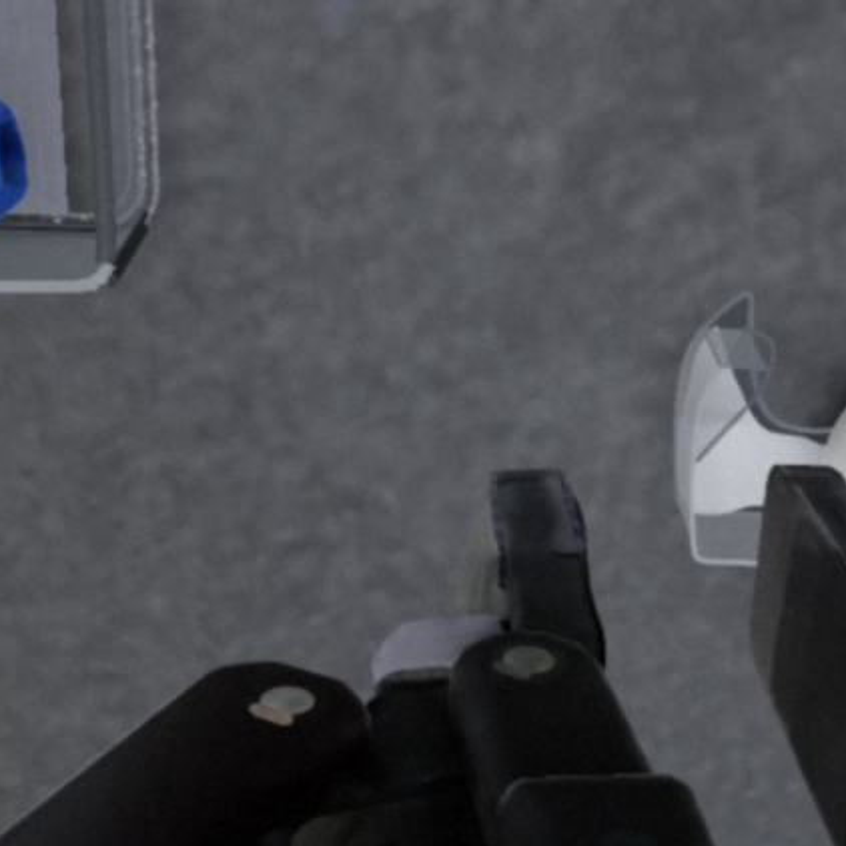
The camera is separated from the spot at (680, 13) by 27.3 centimeters.
The spot at (363, 225) is located 13.7 centimeters from the end effector's fingertips.
The gripper is lined up with the spot at (680, 13) once it moves 2.2 centimeters to the right and 3.8 centimeters up.
